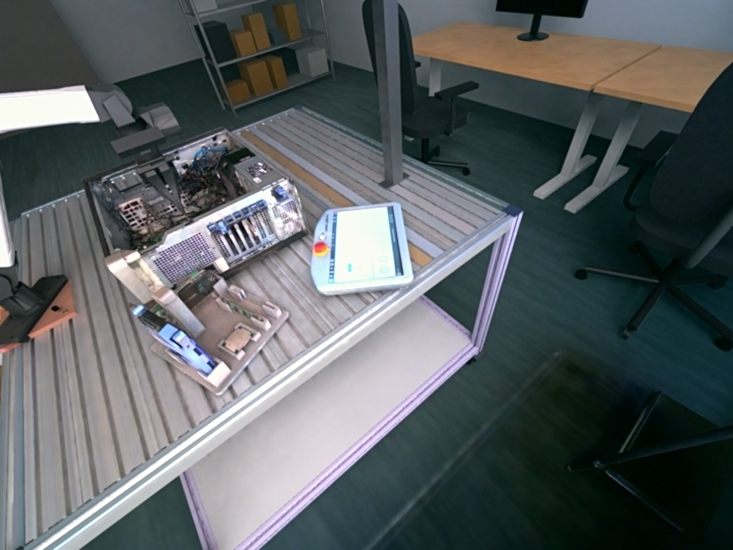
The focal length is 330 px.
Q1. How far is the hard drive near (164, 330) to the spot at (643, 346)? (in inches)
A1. 71.5 in

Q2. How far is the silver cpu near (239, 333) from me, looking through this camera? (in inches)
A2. 26.7 in

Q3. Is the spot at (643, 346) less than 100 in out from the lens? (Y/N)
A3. Y

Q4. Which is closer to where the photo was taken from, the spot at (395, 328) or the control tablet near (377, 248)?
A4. the control tablet near (377, 248)

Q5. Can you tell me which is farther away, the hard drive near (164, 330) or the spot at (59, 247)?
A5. the spot at (59, 247)

